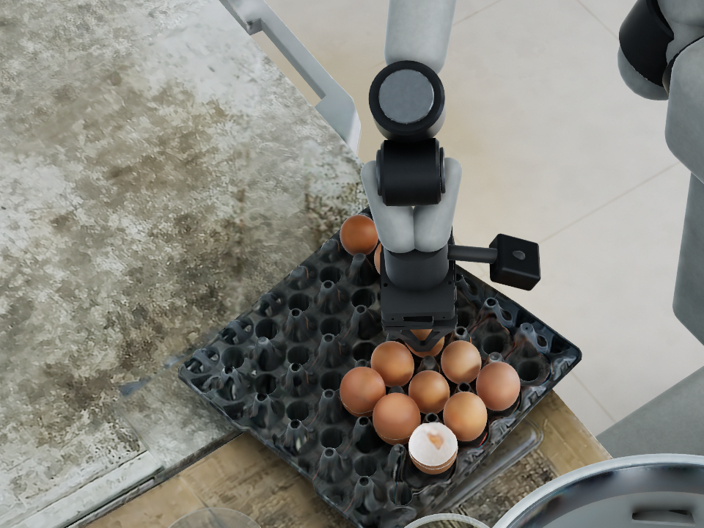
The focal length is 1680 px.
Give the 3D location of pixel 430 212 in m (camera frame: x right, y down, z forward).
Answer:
(0.067, -0.044, 1.445)

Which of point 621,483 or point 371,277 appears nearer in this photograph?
point 621,483

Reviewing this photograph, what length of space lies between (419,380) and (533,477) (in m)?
0.14

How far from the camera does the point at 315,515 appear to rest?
1567 mm

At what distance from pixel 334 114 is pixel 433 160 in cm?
47.9

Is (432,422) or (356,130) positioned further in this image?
(356,130)

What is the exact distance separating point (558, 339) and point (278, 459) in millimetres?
292

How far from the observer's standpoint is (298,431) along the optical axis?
1550 millimetres

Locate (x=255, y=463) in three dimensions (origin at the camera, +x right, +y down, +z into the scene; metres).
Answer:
(-0.092, 0.191, 1.605)

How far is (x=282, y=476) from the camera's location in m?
1.59

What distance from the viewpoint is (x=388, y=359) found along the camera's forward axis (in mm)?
1560

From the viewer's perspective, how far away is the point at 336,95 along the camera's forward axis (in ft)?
6.23

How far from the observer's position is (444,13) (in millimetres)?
1418

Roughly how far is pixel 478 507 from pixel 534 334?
0.17 m

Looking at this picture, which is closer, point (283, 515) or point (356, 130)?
point (283, 515)

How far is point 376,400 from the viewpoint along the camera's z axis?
5.082 ft

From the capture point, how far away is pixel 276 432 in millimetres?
1581
